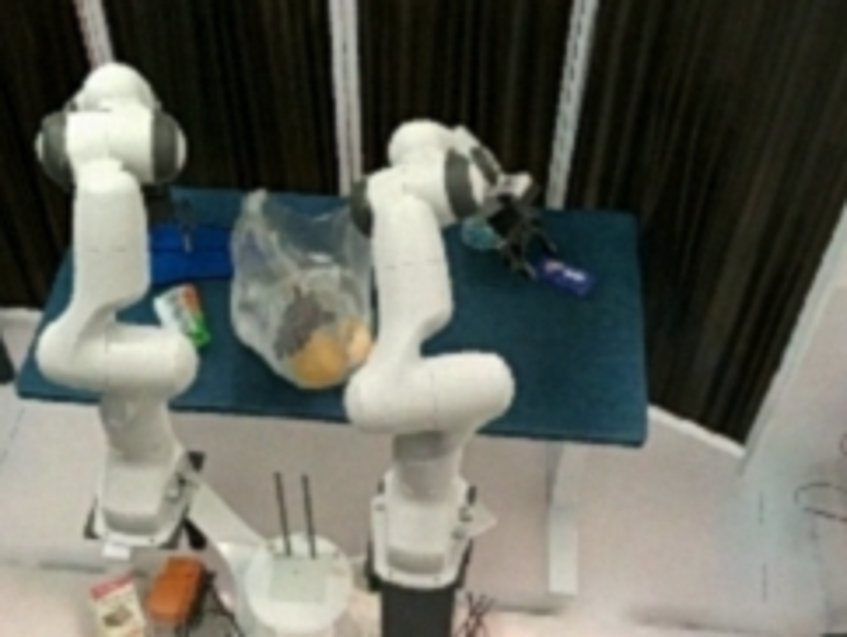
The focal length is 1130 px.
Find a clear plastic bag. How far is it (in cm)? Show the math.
Position in the image: (271, 299)
Endpoints: (302, 214), (302, 388)
Apparent size = 388 - 214 = 174 px
Physical size: about 32.5 cm
Distance from the camera = focal length * physical size / apparent size = 1130 * 32.5 / 174 = 211.1 cm
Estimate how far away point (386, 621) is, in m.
2.194
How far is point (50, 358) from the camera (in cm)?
175.7
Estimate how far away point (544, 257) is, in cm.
234.8
